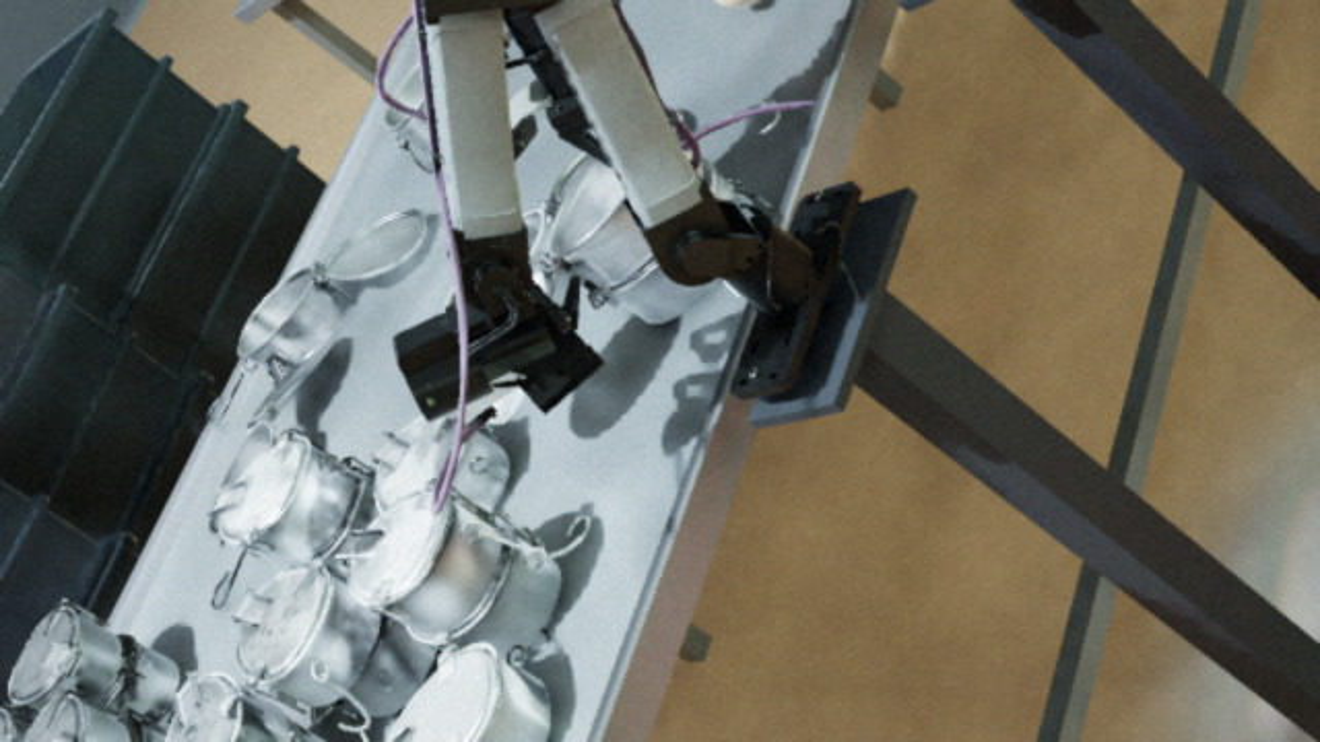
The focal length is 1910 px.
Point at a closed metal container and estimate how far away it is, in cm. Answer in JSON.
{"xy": [417, 559], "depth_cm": 163.0}
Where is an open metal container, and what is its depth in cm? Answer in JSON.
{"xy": [318, 306], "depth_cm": 242.2}
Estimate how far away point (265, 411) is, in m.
2.288
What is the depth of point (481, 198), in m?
1.425
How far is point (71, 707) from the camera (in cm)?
203.8
